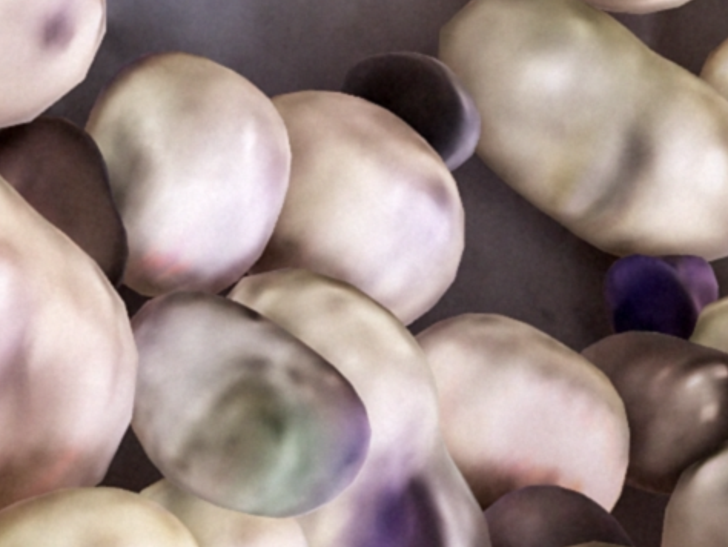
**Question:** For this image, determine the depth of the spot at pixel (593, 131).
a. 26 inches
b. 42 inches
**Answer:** a. 26 inches

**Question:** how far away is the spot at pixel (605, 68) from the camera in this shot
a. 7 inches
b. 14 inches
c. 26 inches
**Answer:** c. 26 inches

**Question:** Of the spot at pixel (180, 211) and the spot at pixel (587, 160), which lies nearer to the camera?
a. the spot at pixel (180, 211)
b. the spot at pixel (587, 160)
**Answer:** a. the spot at pixel (180, 211)

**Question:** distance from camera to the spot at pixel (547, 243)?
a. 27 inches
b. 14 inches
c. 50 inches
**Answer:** a. 27 inches

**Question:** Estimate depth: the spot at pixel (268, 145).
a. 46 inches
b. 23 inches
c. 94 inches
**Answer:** b. 23 inches

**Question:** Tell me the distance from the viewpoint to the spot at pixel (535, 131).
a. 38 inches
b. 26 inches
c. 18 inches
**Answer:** b. 26 inches

